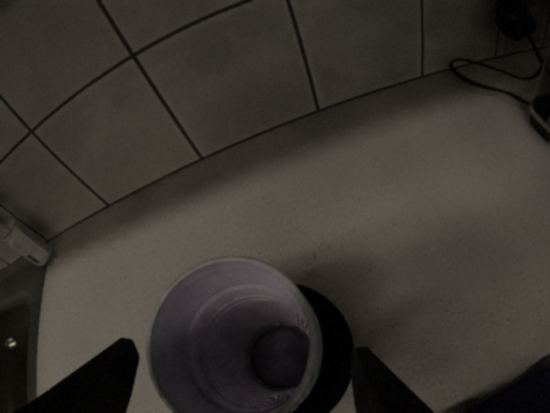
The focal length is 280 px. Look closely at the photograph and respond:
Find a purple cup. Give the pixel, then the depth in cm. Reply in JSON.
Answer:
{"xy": [258, 336], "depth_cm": 23.2}

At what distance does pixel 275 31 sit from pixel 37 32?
1.010ft

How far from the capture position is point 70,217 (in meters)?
0.453

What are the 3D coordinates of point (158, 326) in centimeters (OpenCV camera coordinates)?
(-6.5, 6.7, 14.1)

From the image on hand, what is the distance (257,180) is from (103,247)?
0.280 m

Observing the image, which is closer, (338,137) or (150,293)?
(150,293)

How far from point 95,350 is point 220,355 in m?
0.259

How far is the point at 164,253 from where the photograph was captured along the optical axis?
36.4cm

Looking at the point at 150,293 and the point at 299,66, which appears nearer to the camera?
the point at 150,293

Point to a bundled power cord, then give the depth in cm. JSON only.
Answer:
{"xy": [517, 19], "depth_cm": 24.8}

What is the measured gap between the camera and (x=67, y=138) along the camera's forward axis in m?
0.338

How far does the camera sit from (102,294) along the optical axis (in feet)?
1.169

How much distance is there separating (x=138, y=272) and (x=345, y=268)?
0.905 feet

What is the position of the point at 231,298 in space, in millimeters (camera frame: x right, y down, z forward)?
(-29, 60, 179)

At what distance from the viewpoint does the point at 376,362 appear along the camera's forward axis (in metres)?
0.071

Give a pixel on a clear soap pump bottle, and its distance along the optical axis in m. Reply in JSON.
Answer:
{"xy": [16, 241], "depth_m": 0.364}

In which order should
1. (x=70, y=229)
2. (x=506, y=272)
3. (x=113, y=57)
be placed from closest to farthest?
(x=506, y=272) → (x=113, y=57) → (x=70, y=229)

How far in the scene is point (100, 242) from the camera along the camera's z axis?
419 millimetres

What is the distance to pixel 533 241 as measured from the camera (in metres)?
0.223

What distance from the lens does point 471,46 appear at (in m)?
0.374
